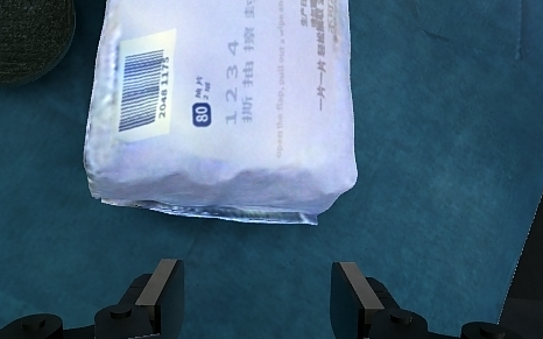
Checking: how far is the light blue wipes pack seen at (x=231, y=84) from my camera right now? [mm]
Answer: 182
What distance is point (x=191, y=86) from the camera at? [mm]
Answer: 179
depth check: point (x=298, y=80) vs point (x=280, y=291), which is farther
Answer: point (x=280, y=291)
